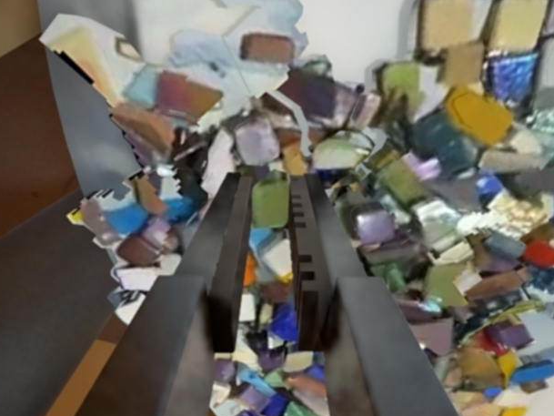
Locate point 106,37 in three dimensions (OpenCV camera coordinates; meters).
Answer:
(-0.043, -0.043, 0.076)

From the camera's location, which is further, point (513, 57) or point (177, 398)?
point (513, 57)

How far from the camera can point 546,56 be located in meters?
0.080

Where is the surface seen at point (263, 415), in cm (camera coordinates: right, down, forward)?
(-0.6, 9.3, 13.8)

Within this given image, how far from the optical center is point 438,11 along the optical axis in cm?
7.6

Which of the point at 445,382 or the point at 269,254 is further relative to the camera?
the point at 445,382

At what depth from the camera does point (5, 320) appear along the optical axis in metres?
0.253

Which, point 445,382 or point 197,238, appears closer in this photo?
point 197,238

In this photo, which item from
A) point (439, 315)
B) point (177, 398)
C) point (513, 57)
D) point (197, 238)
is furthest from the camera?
point (439, 315)

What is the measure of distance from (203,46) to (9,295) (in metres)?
0.310

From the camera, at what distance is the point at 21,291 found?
276 mm

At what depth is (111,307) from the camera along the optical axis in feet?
1.225

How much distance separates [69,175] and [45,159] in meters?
0.042

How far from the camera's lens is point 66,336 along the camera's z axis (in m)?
0.293

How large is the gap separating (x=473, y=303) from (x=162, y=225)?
11.0cm

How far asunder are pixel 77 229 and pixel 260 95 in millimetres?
371

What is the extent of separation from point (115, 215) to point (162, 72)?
4.7 centimetres

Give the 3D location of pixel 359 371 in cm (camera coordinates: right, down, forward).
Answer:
(0.7, 1.5, 2.8)

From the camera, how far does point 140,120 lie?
8.5cm

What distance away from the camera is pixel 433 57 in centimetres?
8.0

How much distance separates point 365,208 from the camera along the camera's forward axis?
9.4 cm

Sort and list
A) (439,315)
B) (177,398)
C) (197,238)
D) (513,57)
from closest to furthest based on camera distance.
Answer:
(177,398) → (197,238) → (513,57) → (439,315)

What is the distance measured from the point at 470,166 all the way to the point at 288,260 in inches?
2.48
